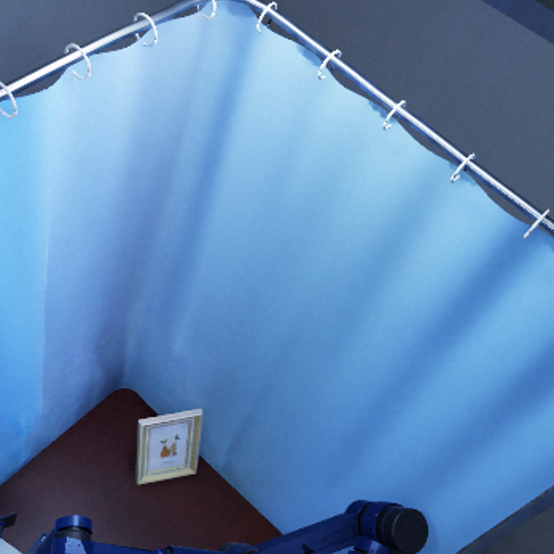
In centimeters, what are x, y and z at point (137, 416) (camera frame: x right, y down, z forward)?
(-36.1, 36.0, 210.2)

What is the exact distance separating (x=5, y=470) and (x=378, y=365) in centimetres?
91.1

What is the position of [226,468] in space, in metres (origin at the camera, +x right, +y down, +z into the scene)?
(-0.128, 0.487, 2.075)

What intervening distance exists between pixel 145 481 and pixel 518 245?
3.941 feet

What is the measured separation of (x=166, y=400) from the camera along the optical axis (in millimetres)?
1998

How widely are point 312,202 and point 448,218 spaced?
242 millimetres

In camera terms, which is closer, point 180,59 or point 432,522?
point 180,59

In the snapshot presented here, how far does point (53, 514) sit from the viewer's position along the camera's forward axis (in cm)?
189.5

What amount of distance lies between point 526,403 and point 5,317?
32.71 inches

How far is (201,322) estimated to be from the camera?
1722 mm

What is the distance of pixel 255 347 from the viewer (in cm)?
166.5

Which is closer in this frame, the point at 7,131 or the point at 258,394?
the point at 7,131

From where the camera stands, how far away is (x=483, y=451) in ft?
4.628

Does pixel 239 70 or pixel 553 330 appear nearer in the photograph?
pixel 553 330

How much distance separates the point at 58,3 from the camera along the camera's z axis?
2485 millimetres

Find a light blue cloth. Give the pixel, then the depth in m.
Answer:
(481, 365), 1.296 m

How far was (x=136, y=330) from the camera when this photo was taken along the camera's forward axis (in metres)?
1.932

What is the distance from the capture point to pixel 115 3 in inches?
107.35
